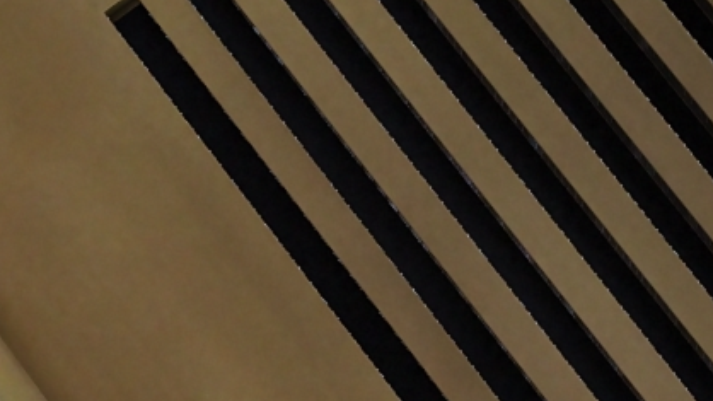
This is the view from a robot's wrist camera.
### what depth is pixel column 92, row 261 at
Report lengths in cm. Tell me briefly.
Depth: 25.0 cm.

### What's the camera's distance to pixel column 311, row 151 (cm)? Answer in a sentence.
I'd estimate 27.4 cm.

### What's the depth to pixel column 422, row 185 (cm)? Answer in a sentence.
The depth is 24.8 cm.

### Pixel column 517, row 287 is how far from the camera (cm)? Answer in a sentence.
I'd estimate 26.8 cm.

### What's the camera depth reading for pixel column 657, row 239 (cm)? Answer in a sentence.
I'd estimate 24.5 cm.

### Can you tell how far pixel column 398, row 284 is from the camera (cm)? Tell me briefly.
Looks like 24.6 cm.

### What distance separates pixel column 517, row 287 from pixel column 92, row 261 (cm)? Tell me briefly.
Around 6.0 cm.

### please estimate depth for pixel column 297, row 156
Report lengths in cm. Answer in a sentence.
The depth is 25.0 cm.

